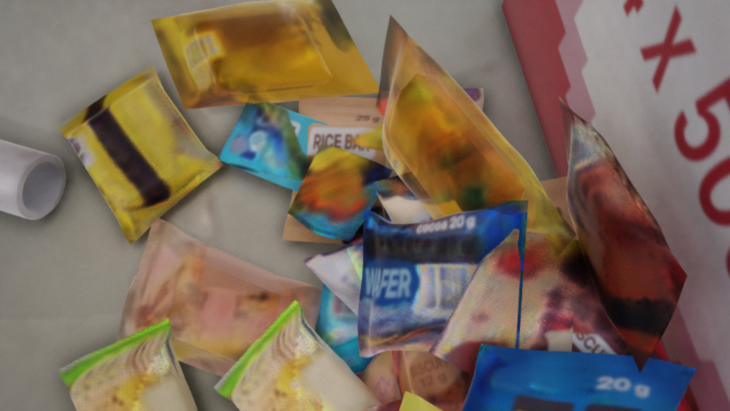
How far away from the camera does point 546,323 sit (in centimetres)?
22.2

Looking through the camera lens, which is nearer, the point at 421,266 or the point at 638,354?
the point at 638,354

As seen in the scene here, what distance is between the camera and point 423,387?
243 mm

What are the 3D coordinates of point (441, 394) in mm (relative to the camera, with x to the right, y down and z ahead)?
(32, 79, 237)

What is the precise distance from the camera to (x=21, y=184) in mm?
315

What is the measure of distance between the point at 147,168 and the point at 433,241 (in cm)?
18.6

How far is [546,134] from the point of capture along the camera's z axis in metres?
0.340

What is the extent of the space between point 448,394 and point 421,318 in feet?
0.107

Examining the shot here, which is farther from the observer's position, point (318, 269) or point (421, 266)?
point (318, 269)

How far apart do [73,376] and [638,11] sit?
0.318 metres

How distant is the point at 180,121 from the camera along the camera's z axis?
0.343 m

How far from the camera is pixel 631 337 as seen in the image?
207 millimetres

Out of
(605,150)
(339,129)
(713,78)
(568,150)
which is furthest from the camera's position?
(339,129)

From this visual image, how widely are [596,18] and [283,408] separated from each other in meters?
0.235

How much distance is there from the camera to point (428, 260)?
24.0 centimetres

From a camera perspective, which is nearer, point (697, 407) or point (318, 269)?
point (697, 407)

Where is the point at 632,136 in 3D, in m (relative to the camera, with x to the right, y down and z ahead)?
(0.112, -0.029, 0.239)

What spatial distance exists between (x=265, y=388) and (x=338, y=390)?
0.038 m

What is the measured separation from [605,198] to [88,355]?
0.269 meters

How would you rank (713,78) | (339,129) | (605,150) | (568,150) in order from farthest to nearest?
1. (339,129)
2. (568,150)
3. (605,150)
4. (713,78)

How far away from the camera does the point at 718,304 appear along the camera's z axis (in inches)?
8.08

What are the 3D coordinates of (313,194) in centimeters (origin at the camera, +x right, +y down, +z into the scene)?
(-2.8, -0.6, 31.2)

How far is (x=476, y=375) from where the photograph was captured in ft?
0.701
